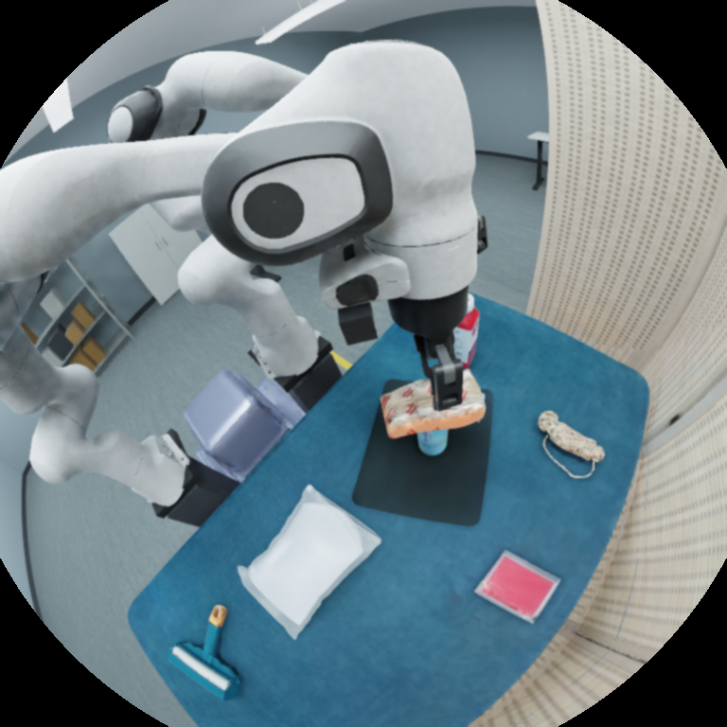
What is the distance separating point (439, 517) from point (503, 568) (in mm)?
155

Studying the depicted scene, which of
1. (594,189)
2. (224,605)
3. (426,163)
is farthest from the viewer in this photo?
(594,189)

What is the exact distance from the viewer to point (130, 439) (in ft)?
1.541

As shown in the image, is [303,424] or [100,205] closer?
[100,205]

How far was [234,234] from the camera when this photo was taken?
0.433 ft

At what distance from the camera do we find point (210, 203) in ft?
0.399

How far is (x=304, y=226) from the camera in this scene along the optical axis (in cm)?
13.3

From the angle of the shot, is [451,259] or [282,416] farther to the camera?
[282,416]

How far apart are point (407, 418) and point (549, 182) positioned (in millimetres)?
881

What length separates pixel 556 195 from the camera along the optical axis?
653 mm

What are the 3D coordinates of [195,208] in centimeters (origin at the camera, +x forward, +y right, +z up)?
(38.6, -29.5, 27.2)

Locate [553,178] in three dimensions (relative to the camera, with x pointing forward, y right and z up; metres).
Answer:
(0.617, 0.597, 0.582)

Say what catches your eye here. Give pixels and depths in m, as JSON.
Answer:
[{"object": "red flat case", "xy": [505, 578], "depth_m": 0.339}, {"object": "white plastic package", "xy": [328, 541], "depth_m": 0.418}]

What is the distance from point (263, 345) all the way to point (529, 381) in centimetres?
61.8

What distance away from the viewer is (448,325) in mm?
232

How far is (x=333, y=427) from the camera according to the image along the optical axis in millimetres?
613

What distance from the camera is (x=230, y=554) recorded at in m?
0.469

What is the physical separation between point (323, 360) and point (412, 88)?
26.60 inches
